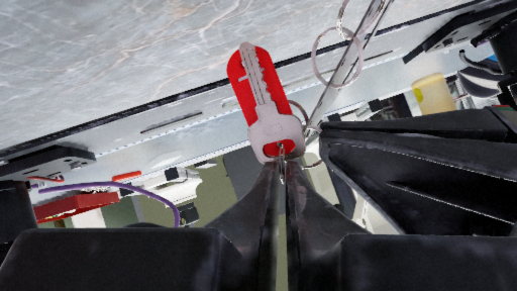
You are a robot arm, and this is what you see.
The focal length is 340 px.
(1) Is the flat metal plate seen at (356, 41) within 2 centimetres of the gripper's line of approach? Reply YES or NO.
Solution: NO.
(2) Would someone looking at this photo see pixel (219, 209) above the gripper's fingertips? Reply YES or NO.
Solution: NO.
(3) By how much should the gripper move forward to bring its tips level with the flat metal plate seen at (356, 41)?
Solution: 0.024 metres.
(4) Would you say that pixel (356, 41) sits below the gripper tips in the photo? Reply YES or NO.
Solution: NO.
